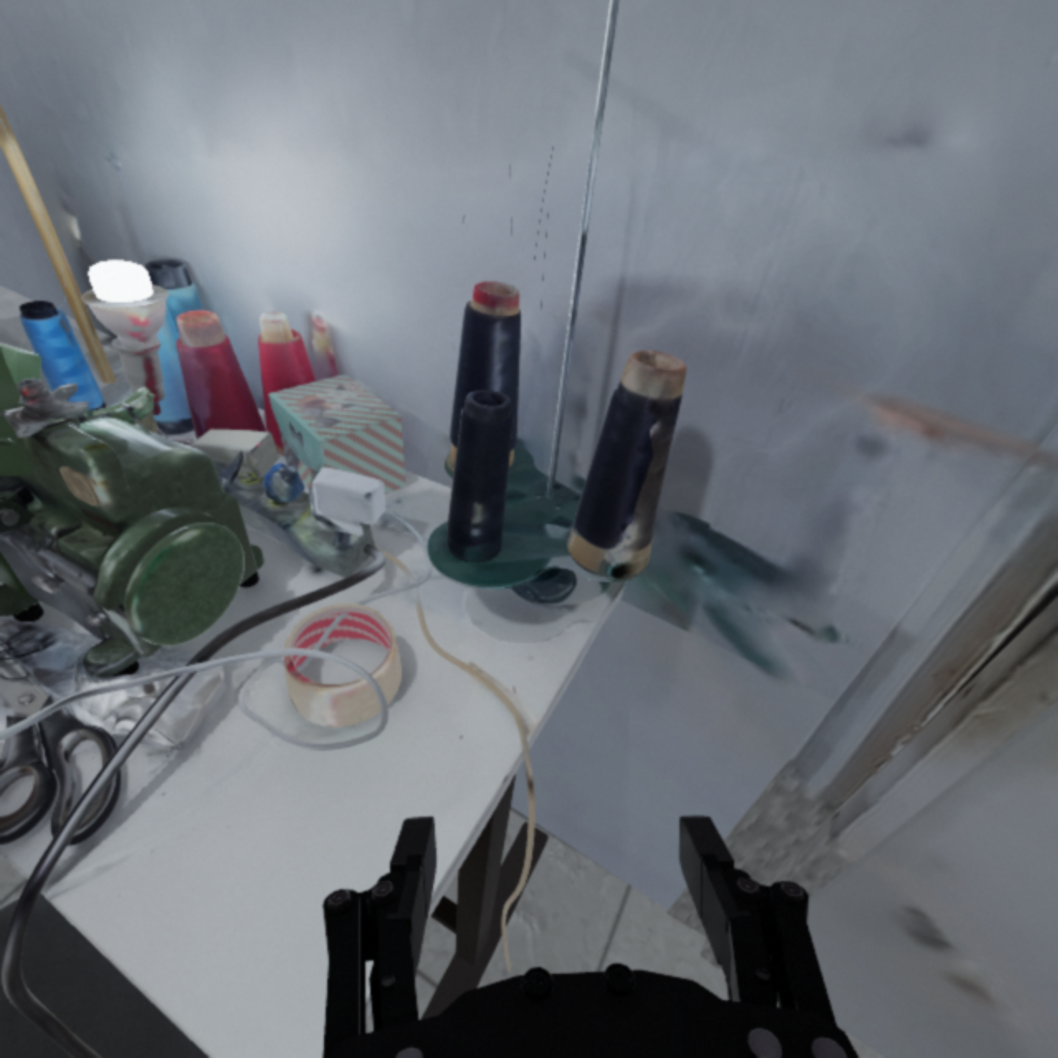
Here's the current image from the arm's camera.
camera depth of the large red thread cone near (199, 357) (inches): 24.5
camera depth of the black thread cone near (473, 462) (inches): 16.3
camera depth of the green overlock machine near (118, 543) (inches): 15.4
